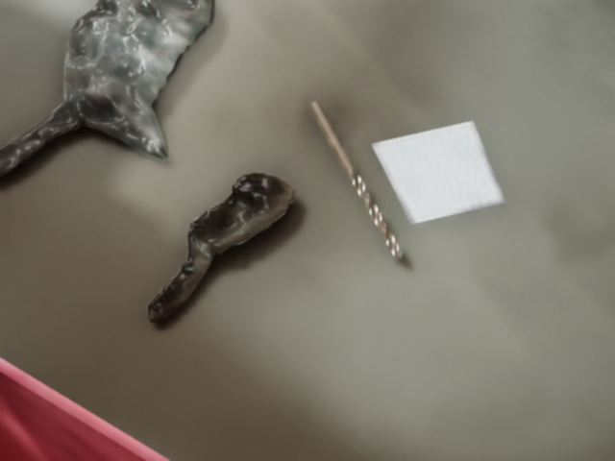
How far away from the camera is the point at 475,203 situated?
21.89 inches

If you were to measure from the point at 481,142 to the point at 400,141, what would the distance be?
25mm

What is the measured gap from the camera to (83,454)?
348 millimetres

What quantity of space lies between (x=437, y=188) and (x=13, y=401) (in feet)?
0.77

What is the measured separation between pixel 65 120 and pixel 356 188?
0.09m

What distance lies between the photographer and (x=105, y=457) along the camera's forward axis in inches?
13.51

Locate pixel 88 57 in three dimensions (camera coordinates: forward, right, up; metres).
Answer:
(0.568, -0.066, 0.052)

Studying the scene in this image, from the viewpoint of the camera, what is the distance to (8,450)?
1.213 feet

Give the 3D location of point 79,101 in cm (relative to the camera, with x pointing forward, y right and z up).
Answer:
(56.1, -6.8, 3.8)

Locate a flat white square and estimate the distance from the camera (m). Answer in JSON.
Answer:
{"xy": [464, 177], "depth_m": 0.559}

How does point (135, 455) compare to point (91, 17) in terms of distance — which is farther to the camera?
point (91, 17)

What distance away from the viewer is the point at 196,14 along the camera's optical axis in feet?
1.88

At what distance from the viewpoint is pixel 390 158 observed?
56.1 cm

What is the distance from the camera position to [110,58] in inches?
22.11

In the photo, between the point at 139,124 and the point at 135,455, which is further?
the point at 139,124

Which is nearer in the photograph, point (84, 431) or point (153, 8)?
point (84, 431)

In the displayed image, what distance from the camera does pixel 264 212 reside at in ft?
1.80
